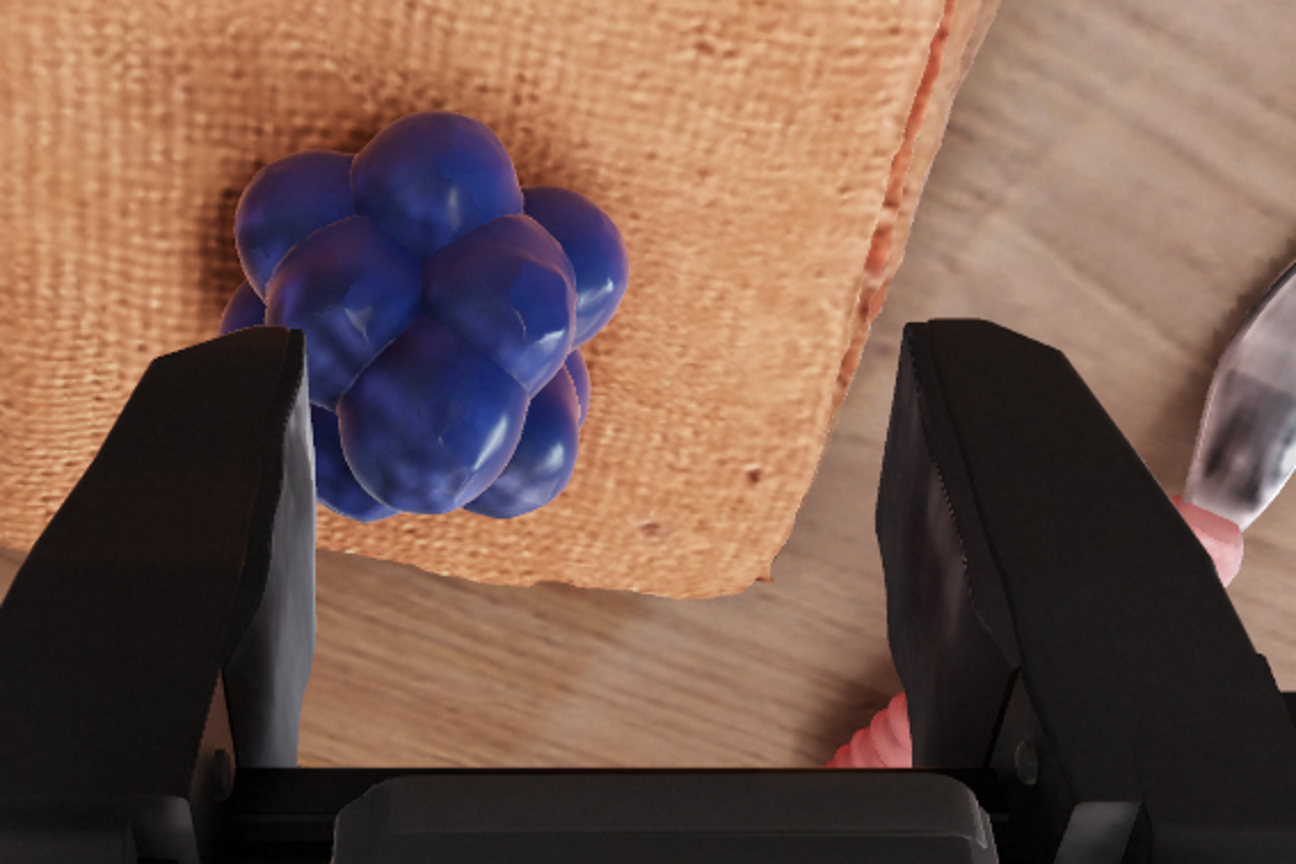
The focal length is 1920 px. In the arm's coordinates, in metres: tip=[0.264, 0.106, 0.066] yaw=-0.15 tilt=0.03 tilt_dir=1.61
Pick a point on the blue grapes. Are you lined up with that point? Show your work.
Blue grapes: pixel (426, 401)
Where the gripper would land: (583, 41)
Gap right in the image ≈ -0.016 m
Gap up in the image ≈ -0.022 m
Image right, in the arm's axes = (cos(yaw), sin(yaw)) = (cos(-0.15), sin(-0.15)) = (0.989, -0.149)
Image up, in the arm's axes = (-sin(yaw), cos(yaw)) = (0.149, 0.989)
Move = gap right × image right + gap up × image up = -0.016 × (0.989, -0.149) + (-0.022) × (0.149, 0.989) = (-0.019, -0.019) m
Target = tip + move = (0.264, 0.106) + (-0.019, -0.019) = (0.245, 0.087) m
Distance to move = √((-0.019)² + (-0.019)²) = 0.027 m
Lined up (within 0.02 m)? 0.027 ≥ 0.02, so no
